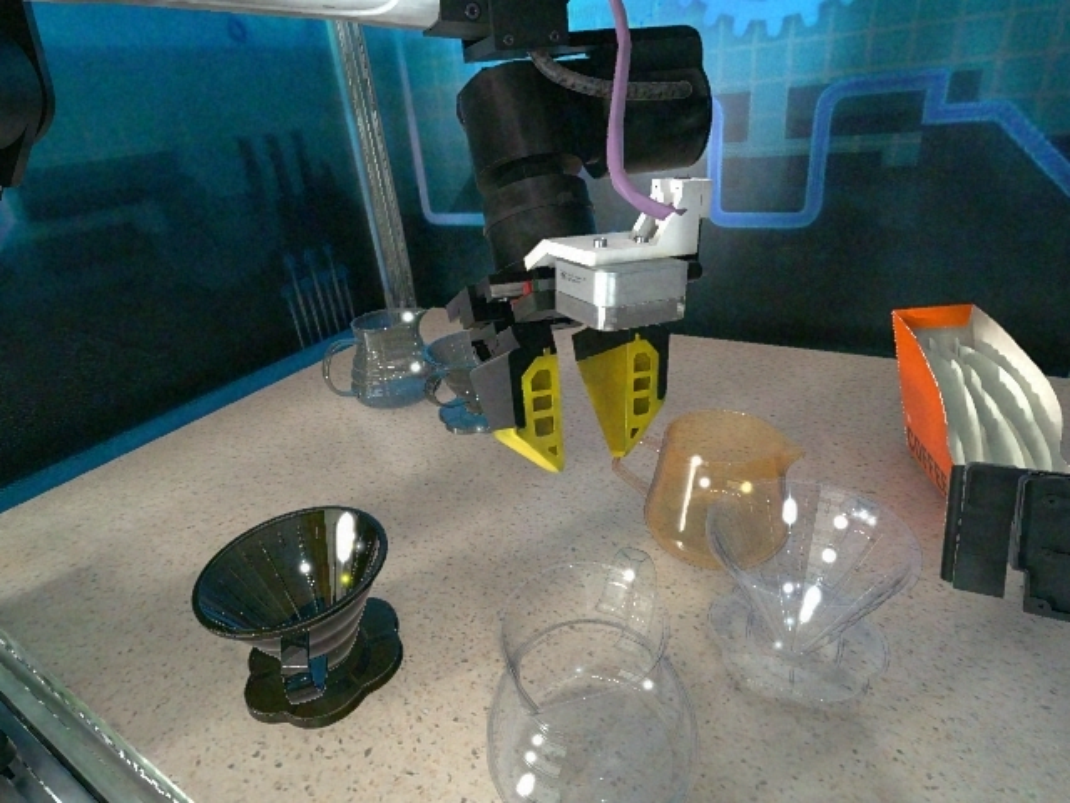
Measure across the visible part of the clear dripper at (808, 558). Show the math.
Physical span: about 12.6 cm
Opposite edges: (763, 695), (833, 483)
Span in the image = sqrt((833 - 763)^2 + (695 - 483)^2) = 223 px
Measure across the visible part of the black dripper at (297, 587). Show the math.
Physical span: about 12.4 cm
Opposite edges: (261, 523), (362, 702)
Span in the image = sqrt((362 - 261)^2 + (702 - 523)^2) = 206 px
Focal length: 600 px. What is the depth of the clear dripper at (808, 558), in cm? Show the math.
Distance = focal length * physical span / span in the image = 600 * 12.6 / 223 = 33.9 cm
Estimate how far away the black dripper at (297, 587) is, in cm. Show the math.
Distance = focal length * physical span / span in the image = 600 * 12.4 / 206 = 36.1 cm
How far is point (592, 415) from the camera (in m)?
0.64
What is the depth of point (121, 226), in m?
0.70
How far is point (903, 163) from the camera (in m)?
0.63
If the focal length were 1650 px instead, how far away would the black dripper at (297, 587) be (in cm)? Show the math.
Distance = focal length * physical span / span in the image = 1650 * 12.4 / 206 = 99.3 cm
